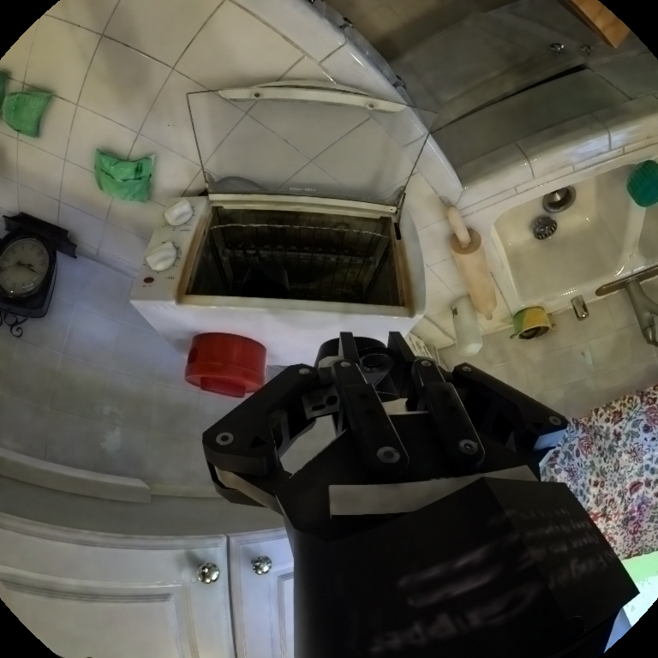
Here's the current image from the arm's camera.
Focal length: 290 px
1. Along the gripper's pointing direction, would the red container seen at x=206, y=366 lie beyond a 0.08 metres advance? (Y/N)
Y
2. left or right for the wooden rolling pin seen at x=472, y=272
right
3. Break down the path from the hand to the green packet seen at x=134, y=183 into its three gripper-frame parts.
left 0.306 metres, up 0.147 metres and forward 0.247 metres
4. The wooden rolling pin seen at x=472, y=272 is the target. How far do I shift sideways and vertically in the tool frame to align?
right 0.251 metres and down 0.017 metres
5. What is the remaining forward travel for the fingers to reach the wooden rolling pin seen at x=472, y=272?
about 0.328 metres
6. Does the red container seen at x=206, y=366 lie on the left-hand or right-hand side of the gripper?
left
